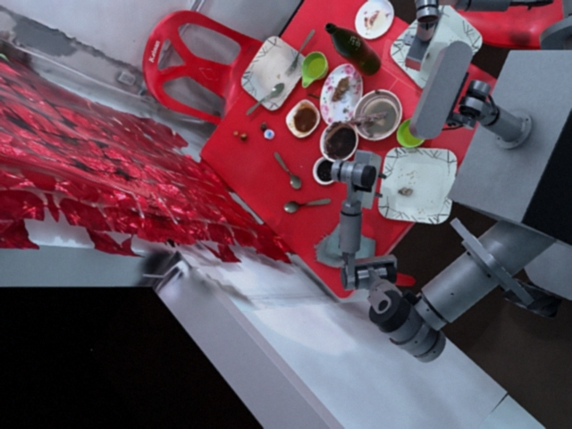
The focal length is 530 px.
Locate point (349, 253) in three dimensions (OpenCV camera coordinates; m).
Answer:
(0.151, 0.093, 1.273)

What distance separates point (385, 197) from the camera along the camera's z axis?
5.057 ft

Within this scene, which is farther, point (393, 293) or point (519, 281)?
point (519, 281)

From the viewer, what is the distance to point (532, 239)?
91.6cm

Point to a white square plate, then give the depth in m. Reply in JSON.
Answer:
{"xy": [434, 206], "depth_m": 1.477}

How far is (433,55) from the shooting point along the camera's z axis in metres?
1.530

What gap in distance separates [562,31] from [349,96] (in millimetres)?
797

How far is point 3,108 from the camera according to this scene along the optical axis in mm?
1189

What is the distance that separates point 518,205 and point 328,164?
2.818 ft

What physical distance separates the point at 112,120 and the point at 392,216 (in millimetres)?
920

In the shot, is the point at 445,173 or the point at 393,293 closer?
the point at 393,293

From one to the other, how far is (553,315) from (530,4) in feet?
3.486

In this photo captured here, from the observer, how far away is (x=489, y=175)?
915 mm

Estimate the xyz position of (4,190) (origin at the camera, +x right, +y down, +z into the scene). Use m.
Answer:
(-0.498, -0.042, 0.939)

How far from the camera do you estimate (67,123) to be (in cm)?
141.4

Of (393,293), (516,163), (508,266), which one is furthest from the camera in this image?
(393,293)

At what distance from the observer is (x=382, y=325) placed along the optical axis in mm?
977

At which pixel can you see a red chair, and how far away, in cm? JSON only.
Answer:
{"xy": [222, 86], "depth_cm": 227.7}

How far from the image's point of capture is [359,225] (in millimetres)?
1249
